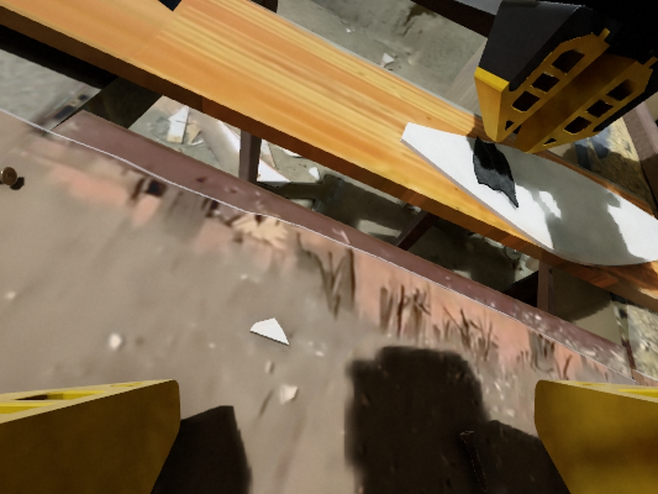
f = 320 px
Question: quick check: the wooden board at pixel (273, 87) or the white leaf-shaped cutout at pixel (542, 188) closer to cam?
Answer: wooden board

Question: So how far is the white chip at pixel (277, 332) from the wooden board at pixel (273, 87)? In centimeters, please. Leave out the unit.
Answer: 13.6

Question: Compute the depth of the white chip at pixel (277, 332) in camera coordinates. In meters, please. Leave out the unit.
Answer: 0.127

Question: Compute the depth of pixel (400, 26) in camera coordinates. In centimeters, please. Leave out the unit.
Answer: 147.2

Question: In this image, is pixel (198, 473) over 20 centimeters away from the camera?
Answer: No

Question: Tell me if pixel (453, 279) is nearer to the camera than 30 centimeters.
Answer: Yes

